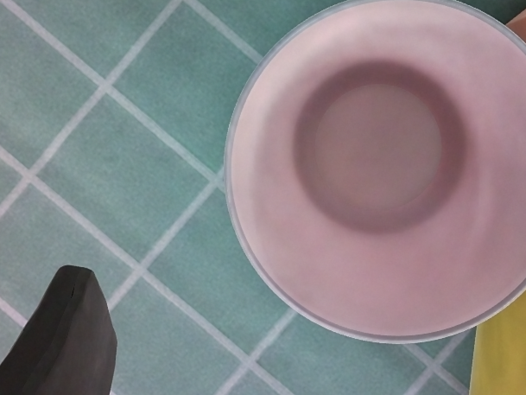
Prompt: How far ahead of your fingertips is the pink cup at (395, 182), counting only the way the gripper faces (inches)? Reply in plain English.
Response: The pink cup at (395, 182) lies ahead of the gripper tips, along the gripper axis, by 4.0 inches.

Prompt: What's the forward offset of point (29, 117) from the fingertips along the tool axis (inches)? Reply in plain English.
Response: Moving straight along its axis, the tool tip reaches the level of point (29, 117) after 4.7 inches.

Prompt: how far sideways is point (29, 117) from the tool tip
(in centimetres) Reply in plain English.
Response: Lining my fingers up with point (29, 117) takes a sideways move of 11.2 centimetres left.

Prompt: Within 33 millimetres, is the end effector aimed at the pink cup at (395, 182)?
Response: No.

